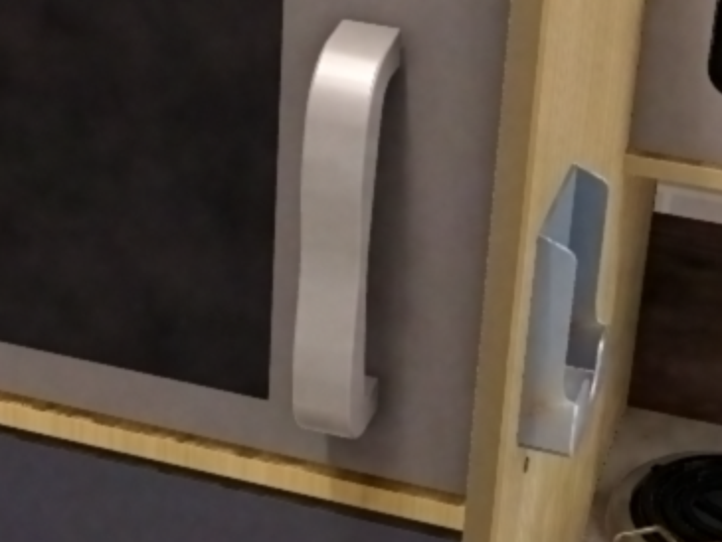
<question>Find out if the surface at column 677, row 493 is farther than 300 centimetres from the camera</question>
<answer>No.</answer>
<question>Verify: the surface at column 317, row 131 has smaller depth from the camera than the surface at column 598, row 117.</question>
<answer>Yes.</answer>
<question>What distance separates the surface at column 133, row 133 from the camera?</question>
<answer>85.8 centimetres.</answer>
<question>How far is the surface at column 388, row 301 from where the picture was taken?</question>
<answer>86.0 centimetres.</answer>
